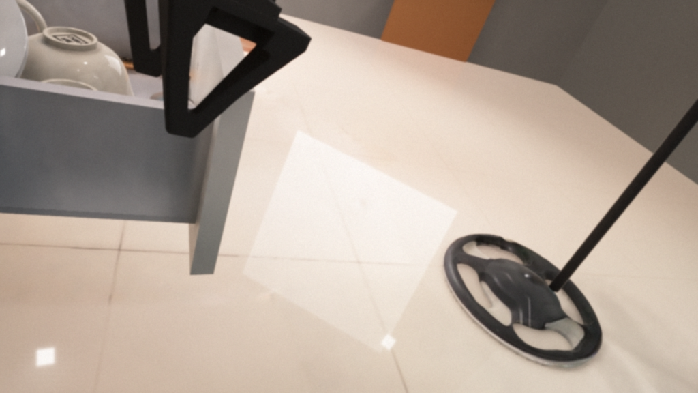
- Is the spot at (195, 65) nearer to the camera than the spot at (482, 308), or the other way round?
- The spot at (195, 65)
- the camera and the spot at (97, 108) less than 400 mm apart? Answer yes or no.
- Yes
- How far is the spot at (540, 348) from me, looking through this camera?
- 1277 mm
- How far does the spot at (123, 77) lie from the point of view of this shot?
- 465 mm
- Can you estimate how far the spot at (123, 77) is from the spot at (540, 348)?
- 1243 mm
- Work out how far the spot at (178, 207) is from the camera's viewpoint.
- 358 mm
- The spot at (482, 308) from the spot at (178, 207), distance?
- 1142 mm
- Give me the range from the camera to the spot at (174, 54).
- 193 mm
